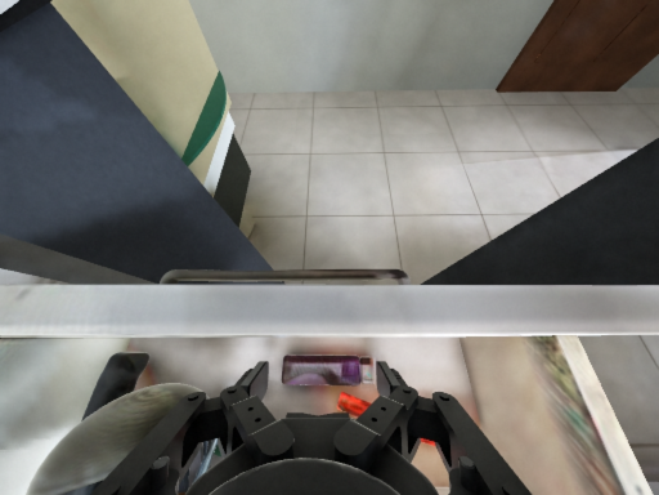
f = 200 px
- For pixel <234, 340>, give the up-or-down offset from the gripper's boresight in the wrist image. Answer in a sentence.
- The up/down move of the end effector in its own frame that lines it up with pixel <234, 340> is 0.016 m up.
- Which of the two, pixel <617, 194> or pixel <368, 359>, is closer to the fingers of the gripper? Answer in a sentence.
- If you compare pixel <617, 194> and pixel <368, 359>, the one nearest the gripper jaws is pixel <368, 359>.
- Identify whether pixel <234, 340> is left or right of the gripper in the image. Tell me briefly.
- To center on pixel <234, 340>, the arm must translate left.
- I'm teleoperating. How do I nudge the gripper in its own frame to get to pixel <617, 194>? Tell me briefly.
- Move 0.297 m right, 0.158 m up and 0.019 m forward.
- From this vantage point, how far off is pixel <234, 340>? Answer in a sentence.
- Seen from the camera, pixel <234, 340> lies at a depth of 0.187 m.
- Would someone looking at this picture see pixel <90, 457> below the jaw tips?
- Yes.
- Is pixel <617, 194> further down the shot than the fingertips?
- No.
